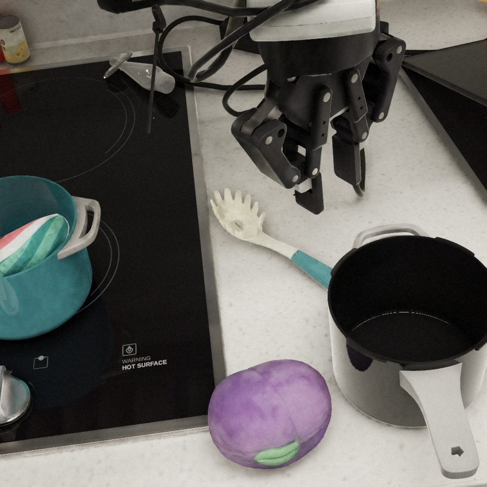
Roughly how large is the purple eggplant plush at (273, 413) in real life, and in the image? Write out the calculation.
True size ≈ 8.2 cm
Edges: (211, 436), (330, 394)
Apparent size = √((330 - 211)² + (436 - 394)²) = 126 px
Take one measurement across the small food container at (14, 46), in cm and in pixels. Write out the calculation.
True size ≈ 5.5 cm
Edges: (5, 15), (20, 65)
Apparent size = √((20 - 5)² + (65 - 15)²) = 52 px
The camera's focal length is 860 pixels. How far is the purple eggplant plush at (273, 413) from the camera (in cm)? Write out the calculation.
Distance = focal length × true size / apparent size = 860 × 8.2 / 126 = 56.0 cm
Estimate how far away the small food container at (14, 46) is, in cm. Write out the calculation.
Distance = focal length × true size / apparent size = 860 × 5.5 / 52 = 91.0 cm
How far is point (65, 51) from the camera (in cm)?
97.8
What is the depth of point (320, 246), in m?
0.729
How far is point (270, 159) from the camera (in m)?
0.533
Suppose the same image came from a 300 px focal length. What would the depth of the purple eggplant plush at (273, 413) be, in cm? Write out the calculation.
Distance = focal length × true size / apparent size = 300 × 8.2 / 126 = 19.5 cm
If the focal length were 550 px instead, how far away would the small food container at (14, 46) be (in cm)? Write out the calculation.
Distance = focal length × true size / apparent size = 550 × 5.5 / 52 = 58.2 cm
